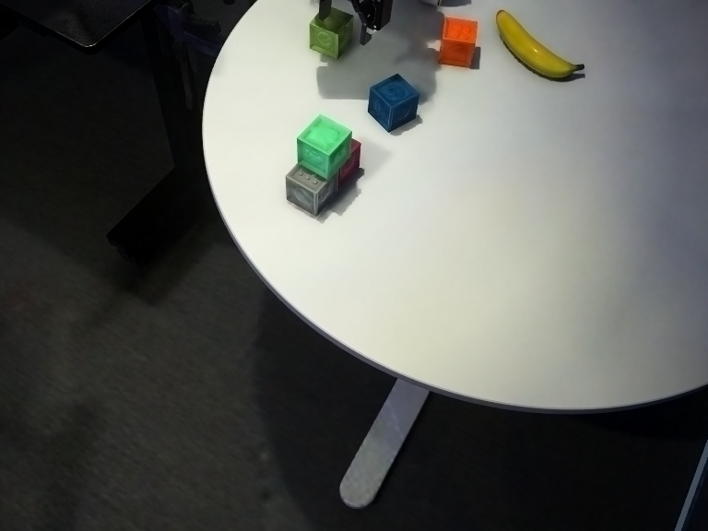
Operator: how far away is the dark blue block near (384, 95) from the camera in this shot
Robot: 1.12 meters.
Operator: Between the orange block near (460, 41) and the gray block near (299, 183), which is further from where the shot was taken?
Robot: The orange block.
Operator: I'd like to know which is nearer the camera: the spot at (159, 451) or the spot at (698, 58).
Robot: The spot at (698, 58).
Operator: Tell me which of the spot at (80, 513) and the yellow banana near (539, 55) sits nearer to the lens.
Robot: The yellow banana near (539, 55).
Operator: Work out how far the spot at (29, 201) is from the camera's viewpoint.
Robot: 1.96 meters.
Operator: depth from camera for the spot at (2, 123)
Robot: 2.10 meters.
